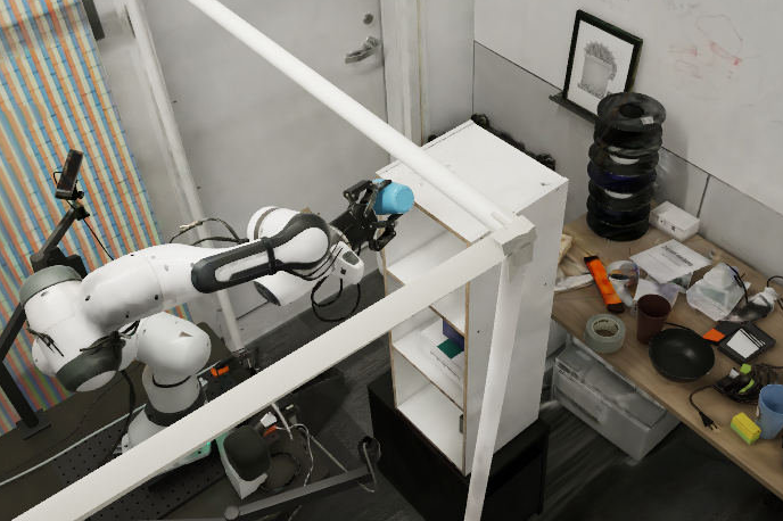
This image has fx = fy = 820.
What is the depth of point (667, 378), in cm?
216.7
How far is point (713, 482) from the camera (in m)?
2.761
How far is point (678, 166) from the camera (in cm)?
261.1
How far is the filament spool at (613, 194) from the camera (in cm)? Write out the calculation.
Physical span ~ 19.0 cm
Opposite edges: (590, 194), (653, 195)
Span in the image = sqrt((653 - 590)**2 + (195 - 194)**2) = 63 px
Depth = focal length * physical span / span in the image = 820 * 19.0 / 63 = 247.3 cm
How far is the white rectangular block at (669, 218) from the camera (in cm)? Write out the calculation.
Physical span ~ 14.7 cm
Opposite edges: (652, 209), (694, 233)
Span in the image = sqrt((694 - 652)**2 + (233 - 209)**2) = 48 px
Depth = focal length * physical span / span in the image = 820 * 14.7 / 48 = 251.1 cm
